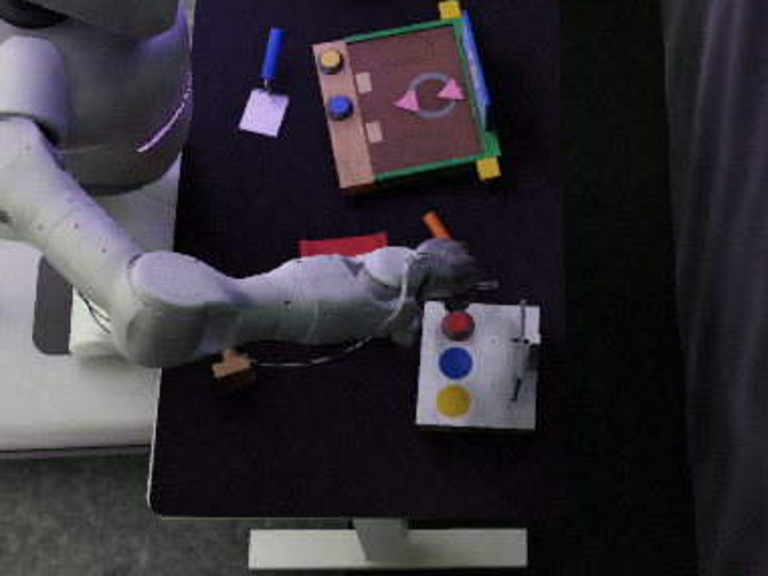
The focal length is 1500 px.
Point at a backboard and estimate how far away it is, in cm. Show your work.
Pixel: (467, 45)
Opposite edges: (462, 21), (489, 126)
Size in the image = √((489 − 462)² + (126 − 21)²) = 108 px
True size ≈ 17.5 cm
Distance from the camera = focal length × true size ÷ size in the image = 1500 × 17.5 ÷ 108 = 243.1 cm
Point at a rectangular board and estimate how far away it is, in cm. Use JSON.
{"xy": [439, 152], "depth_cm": 236.9}
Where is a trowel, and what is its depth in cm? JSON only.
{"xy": [257, 112], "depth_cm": 242.7}
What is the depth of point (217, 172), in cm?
238.3
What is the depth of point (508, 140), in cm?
241.8
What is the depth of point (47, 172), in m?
1.824
